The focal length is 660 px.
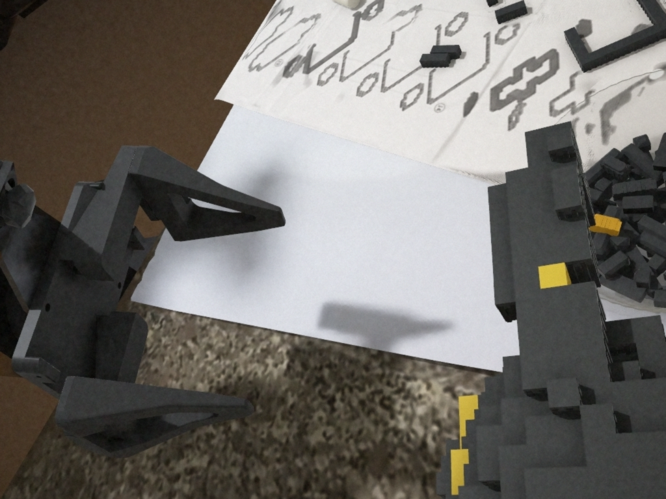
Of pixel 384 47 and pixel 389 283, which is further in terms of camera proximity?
pixel 384 47

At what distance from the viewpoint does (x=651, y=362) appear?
0.573 feet

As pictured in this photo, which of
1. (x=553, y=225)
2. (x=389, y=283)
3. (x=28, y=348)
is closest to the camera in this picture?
(x=553, y=225)

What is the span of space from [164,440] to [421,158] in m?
0.258

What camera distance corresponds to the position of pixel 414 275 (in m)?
0.421

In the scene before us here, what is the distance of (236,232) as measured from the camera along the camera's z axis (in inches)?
14.46

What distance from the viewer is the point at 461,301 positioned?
397 mm

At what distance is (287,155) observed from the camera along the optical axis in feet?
1.743

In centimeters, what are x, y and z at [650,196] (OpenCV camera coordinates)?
(16.9, -2.8, 35.1)

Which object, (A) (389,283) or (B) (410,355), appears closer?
(B) (410,355)

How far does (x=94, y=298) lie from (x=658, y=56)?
0.369m

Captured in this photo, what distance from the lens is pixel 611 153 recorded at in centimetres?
37.7

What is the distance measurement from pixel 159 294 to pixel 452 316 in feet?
0.794

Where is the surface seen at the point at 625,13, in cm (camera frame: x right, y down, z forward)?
(19.8, -16.0, 44.7)

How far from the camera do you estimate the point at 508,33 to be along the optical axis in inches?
19.16

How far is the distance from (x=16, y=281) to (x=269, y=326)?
19.0 cm

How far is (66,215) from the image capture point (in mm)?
325

